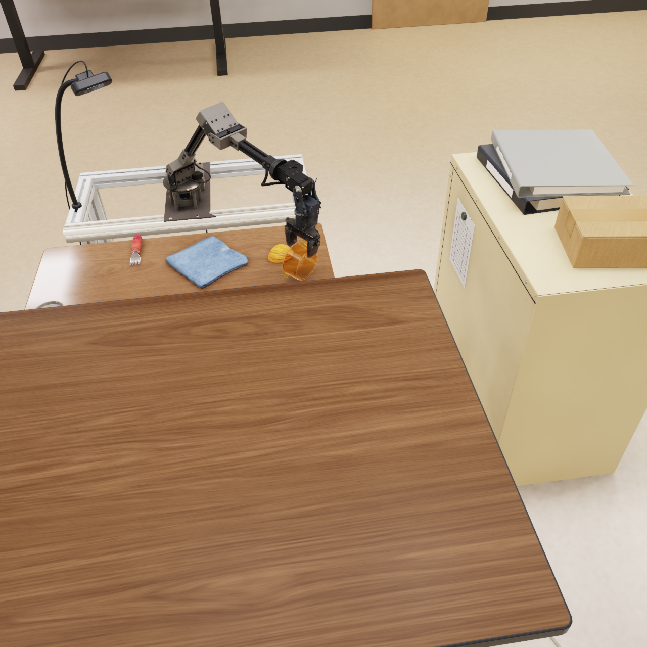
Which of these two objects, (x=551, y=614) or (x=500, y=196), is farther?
(x=500, y=196)

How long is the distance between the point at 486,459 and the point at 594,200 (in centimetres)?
74.5

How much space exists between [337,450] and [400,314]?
342 mm

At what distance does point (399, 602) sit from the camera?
797 millimetres

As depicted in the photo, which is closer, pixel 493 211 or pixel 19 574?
pixel 19 574

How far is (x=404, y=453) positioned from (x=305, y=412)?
0.180 metres

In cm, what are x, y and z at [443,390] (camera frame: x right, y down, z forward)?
(20.8, 11.6, 105.9)

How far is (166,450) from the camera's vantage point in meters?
0.979

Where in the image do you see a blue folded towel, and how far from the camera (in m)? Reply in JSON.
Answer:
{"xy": [191, 262], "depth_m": 1.495}

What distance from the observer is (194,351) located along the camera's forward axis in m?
1.140

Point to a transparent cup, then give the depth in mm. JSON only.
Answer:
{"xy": [302, 265], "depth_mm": 1418}

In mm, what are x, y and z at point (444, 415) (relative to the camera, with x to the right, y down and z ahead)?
(201, 153, 1019)

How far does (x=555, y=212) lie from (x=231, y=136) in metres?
0.803

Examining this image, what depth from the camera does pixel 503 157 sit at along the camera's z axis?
1586mm

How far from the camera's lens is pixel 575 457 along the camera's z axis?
1708 millimetres

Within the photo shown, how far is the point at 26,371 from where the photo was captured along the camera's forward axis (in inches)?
43.74

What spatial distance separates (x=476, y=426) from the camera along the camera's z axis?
1.002 m

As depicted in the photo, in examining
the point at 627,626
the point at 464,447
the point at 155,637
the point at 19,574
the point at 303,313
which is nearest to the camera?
the point at 155,637

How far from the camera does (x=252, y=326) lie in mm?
1186
